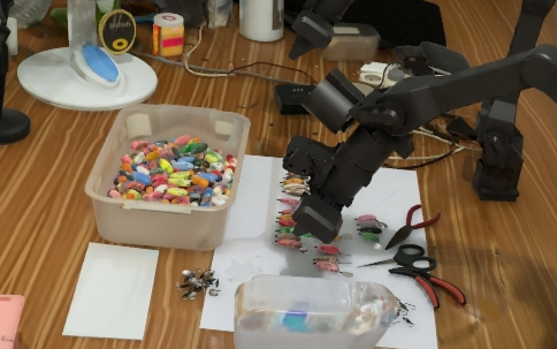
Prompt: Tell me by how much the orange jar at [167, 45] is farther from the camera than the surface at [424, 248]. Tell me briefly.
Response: Roughly 1.6 feet farther from the camera.

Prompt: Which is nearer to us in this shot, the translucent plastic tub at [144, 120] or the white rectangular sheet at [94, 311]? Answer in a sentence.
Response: The white rectangular sheet sits closer.

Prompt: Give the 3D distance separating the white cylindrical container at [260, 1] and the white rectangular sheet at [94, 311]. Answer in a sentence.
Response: They're about 3.3 feet apart.

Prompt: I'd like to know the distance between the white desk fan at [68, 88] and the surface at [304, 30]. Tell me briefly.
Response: Best guess: 1.7 feet.

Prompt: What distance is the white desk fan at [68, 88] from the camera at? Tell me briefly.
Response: 5.8 feet.

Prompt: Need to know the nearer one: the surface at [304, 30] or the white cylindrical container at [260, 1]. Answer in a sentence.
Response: The closer one is the surface at [304, 30].

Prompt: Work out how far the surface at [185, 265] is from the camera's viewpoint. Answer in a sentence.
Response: That's 4.5 feet.

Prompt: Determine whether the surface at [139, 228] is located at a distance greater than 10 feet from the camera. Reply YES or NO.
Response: NO

